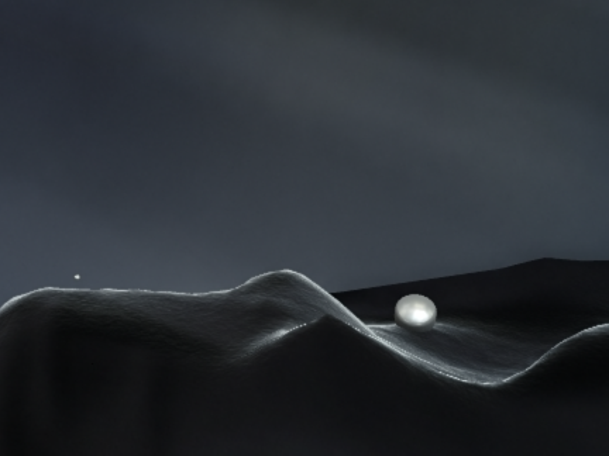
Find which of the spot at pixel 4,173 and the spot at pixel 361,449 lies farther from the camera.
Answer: The spot at pixel 4,173
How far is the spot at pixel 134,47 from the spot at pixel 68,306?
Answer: About 202 millimetres
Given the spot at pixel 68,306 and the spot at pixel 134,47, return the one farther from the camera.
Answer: The spot at pixel 134,47
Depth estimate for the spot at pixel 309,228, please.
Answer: About 362 millimetres
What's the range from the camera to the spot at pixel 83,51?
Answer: About 400 millimetres
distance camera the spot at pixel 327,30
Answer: About 415 millimetres
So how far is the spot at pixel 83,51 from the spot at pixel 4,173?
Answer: About 64 millimetres
